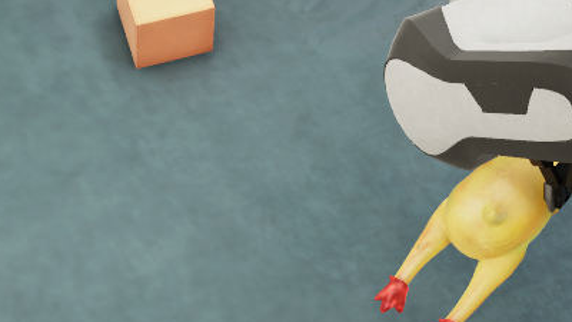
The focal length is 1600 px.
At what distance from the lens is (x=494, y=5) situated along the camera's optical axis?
0.95 metres

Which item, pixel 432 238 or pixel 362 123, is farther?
pixel 362 123

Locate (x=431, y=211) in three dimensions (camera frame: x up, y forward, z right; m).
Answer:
(-0.043, 1.387, 0.125)

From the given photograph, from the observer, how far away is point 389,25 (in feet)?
4.84

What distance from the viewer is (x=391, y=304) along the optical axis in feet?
4.01

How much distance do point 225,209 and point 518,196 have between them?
10.98 inches

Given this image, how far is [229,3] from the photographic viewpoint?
4.840ft

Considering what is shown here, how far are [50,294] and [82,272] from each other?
0.03 metres

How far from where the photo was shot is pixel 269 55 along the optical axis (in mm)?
1451

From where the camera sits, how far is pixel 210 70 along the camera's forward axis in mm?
1439

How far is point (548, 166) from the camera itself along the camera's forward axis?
1186 millimetres

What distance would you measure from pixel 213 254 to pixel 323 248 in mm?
94

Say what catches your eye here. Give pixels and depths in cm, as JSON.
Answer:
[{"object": "yellow rubber chicken", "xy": [511, 211], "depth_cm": 120.7}]

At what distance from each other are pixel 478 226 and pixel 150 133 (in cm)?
33.4

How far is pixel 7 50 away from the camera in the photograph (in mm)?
1434

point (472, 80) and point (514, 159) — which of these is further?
point (514, 159)

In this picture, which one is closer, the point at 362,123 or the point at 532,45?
the point at 532,45

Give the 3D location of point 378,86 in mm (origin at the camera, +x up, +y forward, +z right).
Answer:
(67, 1444, 83)
